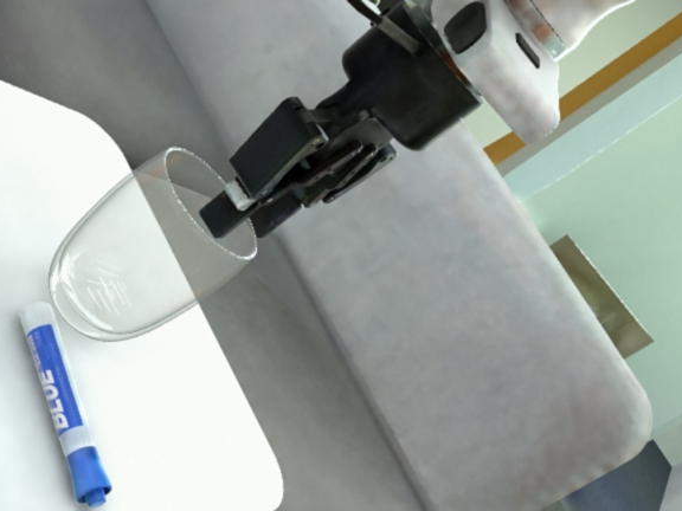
How far is the blue marker at x=45, y=336 located from the spot at x=454, y=146 (centimetres)? Round it. Use a full sentence.
=> Taking depth into account, the blue marker at x=45, y=336 and the spot at x=454, y=146 are 107 centimetres apart.
The clear glass cup at x=145, y=227 and the spot at x=368, y=510: distance (centimetres)? Round it. Use a full sentence.
=> The segment joining the clear glass cup at x=145, y=227 and the spot at x=368, y=510 has a length of 78 centimetres.
what is distance of the clear glass cup at x=145, y=227 to the camera
Give it in centimetres. Round it. Use a full sentence.
=> The z-distance from the camera to the clear glass cup at x=145, y=227 is 48 centimetres.
Of the two, the blue marker at x=45, y=336 and the spot at x=206, y=138, which one is farther back? Use a full sentence.
=> When the blue marker at x=45, y=336 and the spot at x=206, y=138 are compared by camera distance, the farther is the spot at x=206, y=138.
Given the spot at x=368, y=510 and the spot at x=442, y=241, return the one closer to the camera. Use a full sentence.
=> Out of the spot at x=368, y=510 and the spot at x=442, y=241, closest to the camera is the spot at x=368, y=510.
